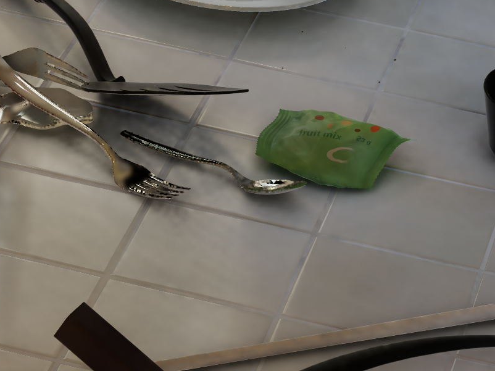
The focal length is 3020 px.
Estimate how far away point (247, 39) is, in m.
2.244
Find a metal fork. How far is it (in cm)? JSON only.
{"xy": [136, 173], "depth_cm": 203.4}
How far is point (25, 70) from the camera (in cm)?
212.8
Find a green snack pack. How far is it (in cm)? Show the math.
Pixel: (310, 149)
Endpoints: (262, 129), (384, 164)
Apparent size = √((384 − 262)² + (164 − 129)²) = 127 px
Physical size ≈ 8.8 cm
Distance = focal length × physical size ÷ apparent size = 3020 × 8.8 ÷ 127 = 209.3 cm
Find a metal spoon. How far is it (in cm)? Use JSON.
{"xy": [247, 183], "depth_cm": 204.2}
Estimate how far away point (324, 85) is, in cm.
218.9
